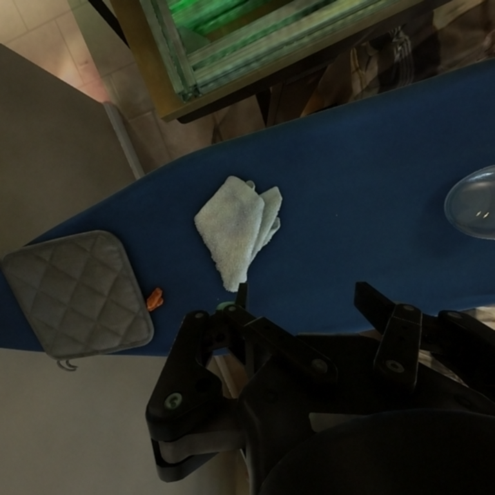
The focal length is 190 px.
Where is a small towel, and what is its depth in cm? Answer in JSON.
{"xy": [227, 214], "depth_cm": 26.5}
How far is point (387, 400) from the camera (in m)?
0.061
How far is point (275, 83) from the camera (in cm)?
39.4
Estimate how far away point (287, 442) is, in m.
0.051
